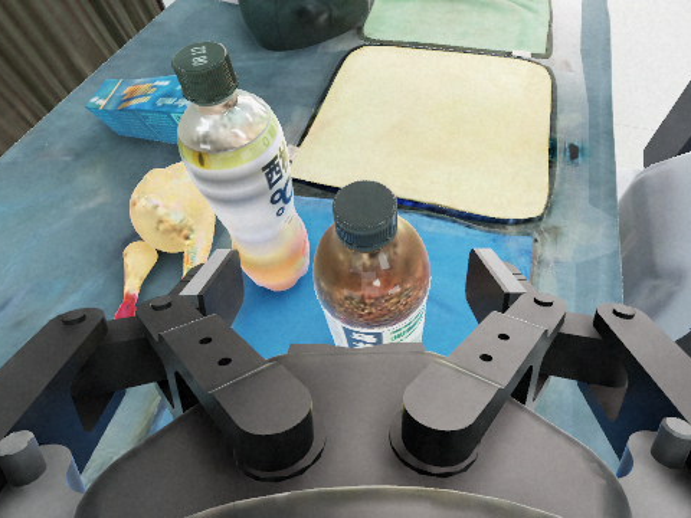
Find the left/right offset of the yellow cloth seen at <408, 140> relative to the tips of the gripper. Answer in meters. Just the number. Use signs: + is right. 0.063
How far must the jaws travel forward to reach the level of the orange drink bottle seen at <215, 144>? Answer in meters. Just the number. 0.096
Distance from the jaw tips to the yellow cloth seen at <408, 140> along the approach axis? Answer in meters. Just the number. 0.346
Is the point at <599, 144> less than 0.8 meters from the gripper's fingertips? yes
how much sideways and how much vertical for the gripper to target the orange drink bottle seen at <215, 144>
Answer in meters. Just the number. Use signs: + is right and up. -0.079, 0.033
